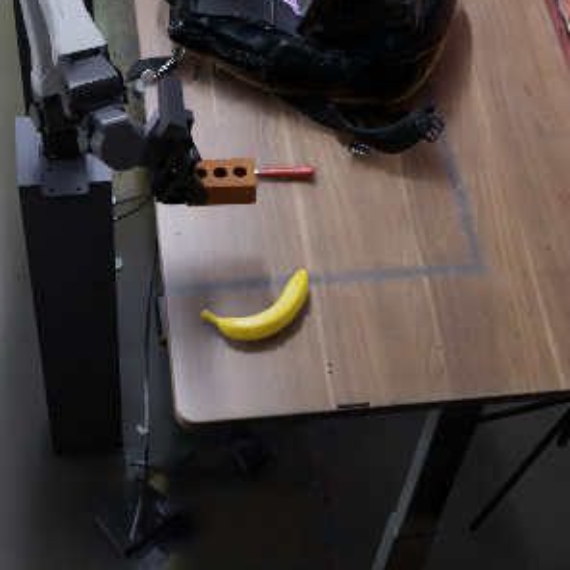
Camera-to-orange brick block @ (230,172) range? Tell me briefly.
Maybe 6.2 feet.
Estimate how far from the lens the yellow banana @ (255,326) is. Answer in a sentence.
The yellow banana @ (255,326) sits about 6.2 feet away.
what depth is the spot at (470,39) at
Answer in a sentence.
Its depth is about 7.6 feet.
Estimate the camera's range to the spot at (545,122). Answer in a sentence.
That's 7.2 feet.
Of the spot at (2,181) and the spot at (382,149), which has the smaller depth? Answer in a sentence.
The spot at (382,149) sits closer.
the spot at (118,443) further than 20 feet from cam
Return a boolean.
false
